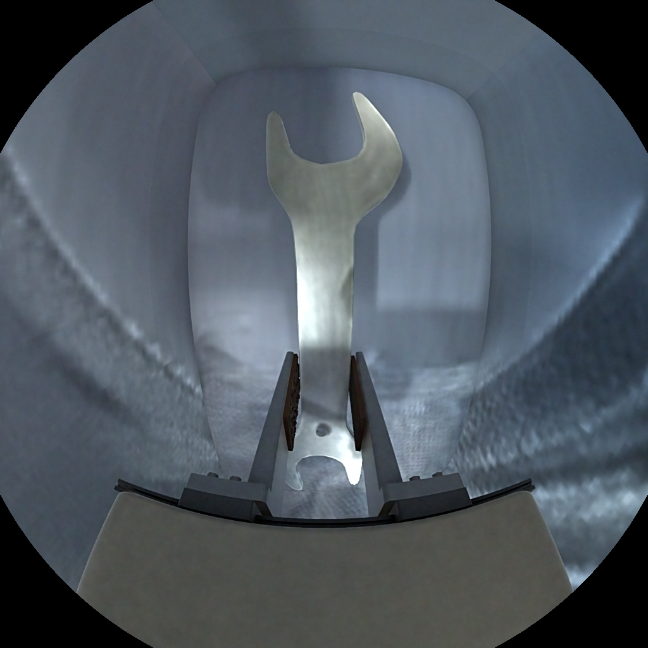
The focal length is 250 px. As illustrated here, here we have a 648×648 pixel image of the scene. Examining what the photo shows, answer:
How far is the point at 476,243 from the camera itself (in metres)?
0.171

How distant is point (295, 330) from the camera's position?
189 mm

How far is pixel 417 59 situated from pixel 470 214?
0.138m

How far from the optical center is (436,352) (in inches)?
7.65

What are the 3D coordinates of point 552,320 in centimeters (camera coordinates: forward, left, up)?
(11.4, -14.4, 0.2)

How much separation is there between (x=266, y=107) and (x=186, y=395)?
240 mm

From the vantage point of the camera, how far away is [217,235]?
17.0 cm

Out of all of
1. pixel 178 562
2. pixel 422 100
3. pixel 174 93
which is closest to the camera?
pixel 178 562

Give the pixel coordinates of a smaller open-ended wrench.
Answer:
(331, 188)

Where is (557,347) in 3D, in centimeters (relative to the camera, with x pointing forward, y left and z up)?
(10.9, -14.5, -1.4)

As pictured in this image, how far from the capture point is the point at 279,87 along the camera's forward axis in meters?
0.137

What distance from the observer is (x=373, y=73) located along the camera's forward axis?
0.435ft

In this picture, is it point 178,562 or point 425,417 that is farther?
point 425,417

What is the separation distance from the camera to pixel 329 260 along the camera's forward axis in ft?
0.396

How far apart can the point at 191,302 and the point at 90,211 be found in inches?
4.51

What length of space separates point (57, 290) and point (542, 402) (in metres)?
0.274

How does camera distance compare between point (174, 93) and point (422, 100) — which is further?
point (422, 100)

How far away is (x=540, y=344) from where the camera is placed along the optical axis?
0.409ft
